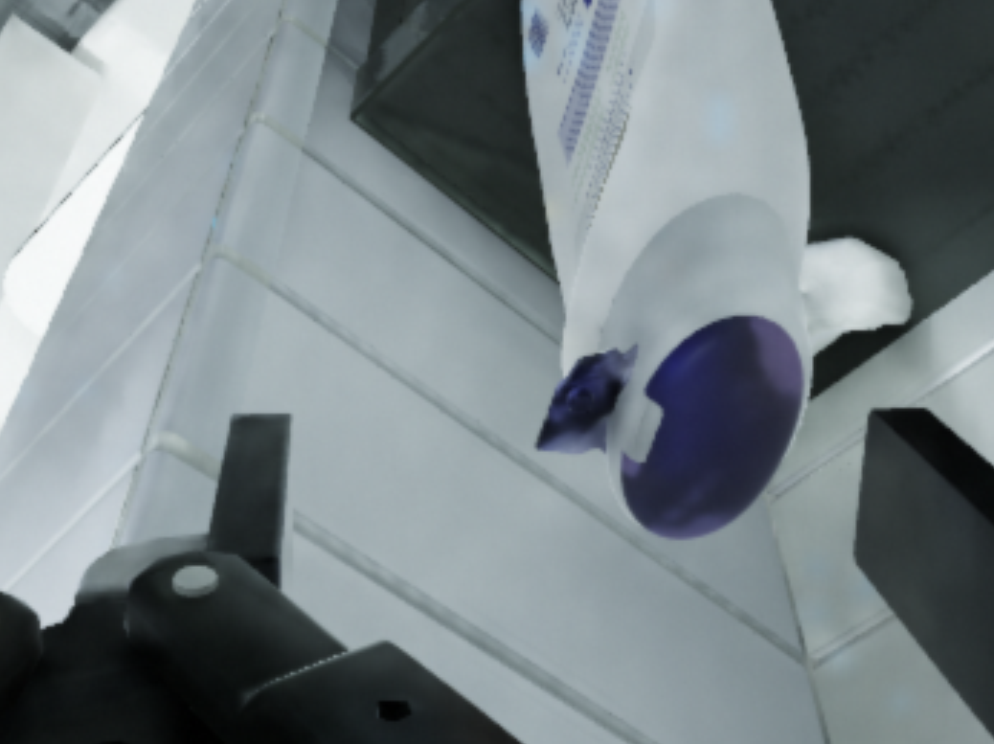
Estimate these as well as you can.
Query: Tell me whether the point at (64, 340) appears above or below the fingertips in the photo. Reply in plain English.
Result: In the photo, the point at (64, 340) is above the fingertips.
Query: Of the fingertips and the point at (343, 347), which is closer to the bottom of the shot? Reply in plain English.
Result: The fingertips are nearer the bottom of the shot than the point at (343, 347).
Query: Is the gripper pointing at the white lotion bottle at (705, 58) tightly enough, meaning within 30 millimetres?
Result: nope
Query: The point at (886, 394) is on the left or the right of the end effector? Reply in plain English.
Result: In the photo, the point at (886, 394) is found to the right of the gripper.
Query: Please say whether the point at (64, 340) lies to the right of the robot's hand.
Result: nope
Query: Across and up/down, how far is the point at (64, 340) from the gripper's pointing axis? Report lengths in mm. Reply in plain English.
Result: To line the gripper up with the point at (64, 340) in its own frame, it should move 118 millimetres left and 78 millimetres down.
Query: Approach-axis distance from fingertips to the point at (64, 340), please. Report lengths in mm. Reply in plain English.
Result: Ignoring sideways offset, the point at (64, 340) is ahead of the fingertips along the approach axis by 274 millimetres.
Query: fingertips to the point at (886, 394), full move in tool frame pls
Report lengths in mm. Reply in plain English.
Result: In the end effector's own frame, reaching the point at (886, 394) takes a move of 169 millimetres right, 105 millimetres down and 275 millimetres forward.
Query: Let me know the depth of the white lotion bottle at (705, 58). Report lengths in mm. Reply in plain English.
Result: The white lotion bottle at (705, 58) has a depth from the camera of 250 millimetres.
